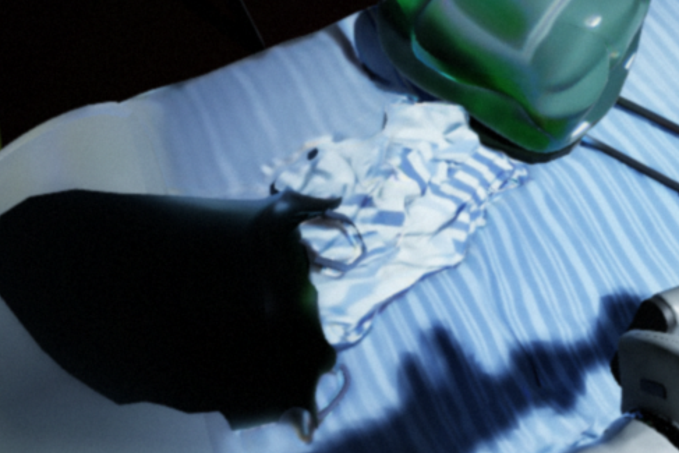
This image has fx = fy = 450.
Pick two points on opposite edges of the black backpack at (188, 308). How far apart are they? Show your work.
Physical span ≈ 48.0 cm
Edges: (12, 311), (319, 307)
Span in pixels = √((319 - 12)² + (311 - 307)²) = 307 px
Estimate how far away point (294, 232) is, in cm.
74.2
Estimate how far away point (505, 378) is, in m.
0.693
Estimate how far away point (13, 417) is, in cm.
70.0
